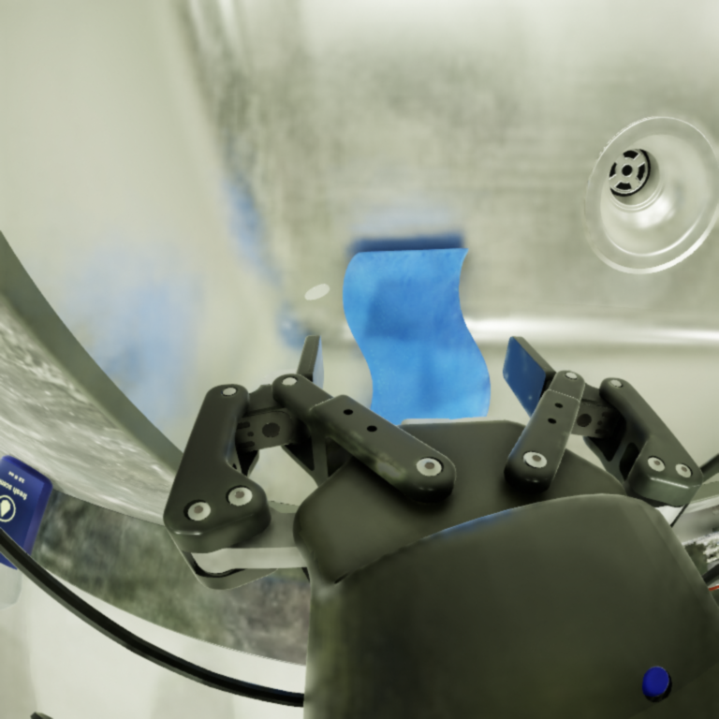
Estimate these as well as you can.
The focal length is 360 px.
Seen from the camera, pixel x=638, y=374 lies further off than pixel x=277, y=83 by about 83 millimetres.
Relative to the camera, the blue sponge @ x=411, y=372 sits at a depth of 198 millimetres.
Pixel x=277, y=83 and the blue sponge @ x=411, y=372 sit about 166 millimetres from each other.
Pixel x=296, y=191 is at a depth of 185 millimetres.
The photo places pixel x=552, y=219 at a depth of 186 millimetres.
